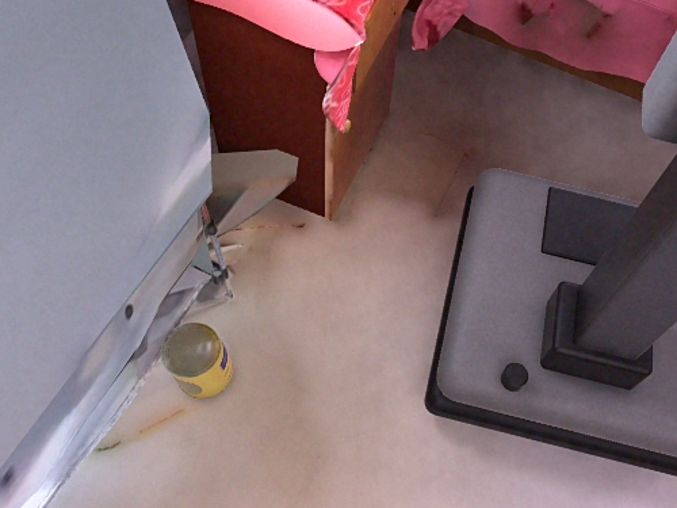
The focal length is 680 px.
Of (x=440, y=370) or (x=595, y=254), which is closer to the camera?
(x=440, y=370)

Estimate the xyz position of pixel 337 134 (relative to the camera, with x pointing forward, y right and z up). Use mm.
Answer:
(1230, 0, 217)

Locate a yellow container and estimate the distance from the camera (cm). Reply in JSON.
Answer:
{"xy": [191, 359], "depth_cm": 117.4}

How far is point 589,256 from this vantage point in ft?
3.932

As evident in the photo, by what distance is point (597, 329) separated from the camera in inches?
38.18

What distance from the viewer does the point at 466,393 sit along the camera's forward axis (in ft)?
3.624

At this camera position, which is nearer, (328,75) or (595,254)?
(328,75)

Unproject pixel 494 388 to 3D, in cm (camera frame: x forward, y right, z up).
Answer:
(109.4, 25.3, -21.6)

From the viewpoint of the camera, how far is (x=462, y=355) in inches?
43.89

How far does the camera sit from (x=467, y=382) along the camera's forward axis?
1.099 m

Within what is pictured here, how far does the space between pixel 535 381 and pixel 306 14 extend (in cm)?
67.3

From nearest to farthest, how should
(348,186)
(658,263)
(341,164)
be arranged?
(658,263), (341,164), (348,186)

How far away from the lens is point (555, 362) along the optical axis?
1.065 metres

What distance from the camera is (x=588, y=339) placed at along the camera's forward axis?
1003 millimetres

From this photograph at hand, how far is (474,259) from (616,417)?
13.79 inches

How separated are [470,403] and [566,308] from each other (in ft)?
0.732

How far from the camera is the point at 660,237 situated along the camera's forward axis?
75.0 centimetres

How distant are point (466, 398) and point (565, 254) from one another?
1.055 feet
